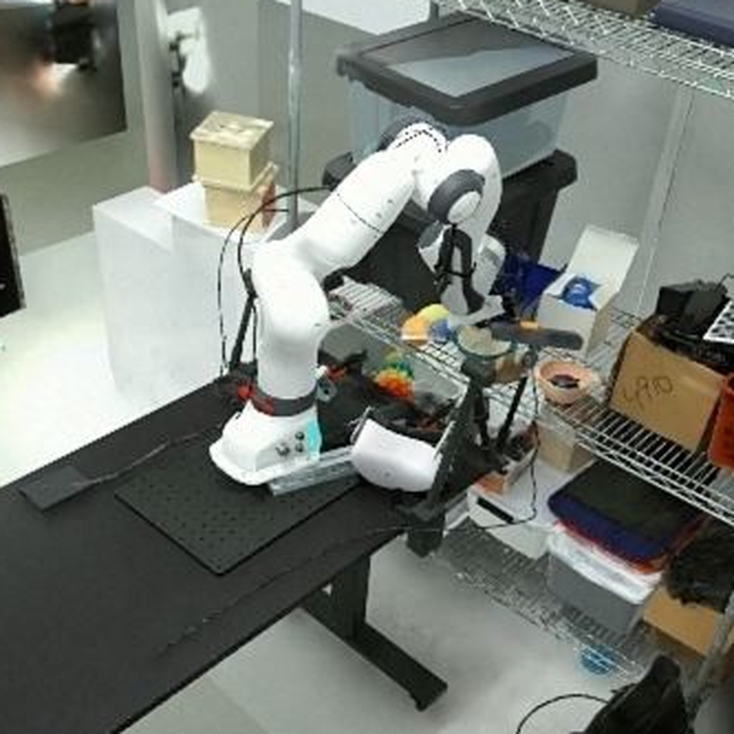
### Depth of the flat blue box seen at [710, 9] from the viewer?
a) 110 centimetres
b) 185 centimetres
b

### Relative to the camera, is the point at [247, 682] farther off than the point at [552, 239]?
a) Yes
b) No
b

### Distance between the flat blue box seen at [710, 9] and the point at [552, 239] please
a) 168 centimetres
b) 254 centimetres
a

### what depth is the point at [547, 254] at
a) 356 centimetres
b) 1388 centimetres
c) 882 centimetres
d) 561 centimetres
a

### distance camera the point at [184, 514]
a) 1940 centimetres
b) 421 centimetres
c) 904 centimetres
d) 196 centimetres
d

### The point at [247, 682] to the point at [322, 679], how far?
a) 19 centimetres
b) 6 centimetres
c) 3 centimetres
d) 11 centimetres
a

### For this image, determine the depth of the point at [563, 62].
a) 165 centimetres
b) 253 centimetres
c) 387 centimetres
b

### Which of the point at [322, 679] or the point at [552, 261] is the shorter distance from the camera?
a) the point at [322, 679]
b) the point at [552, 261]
a

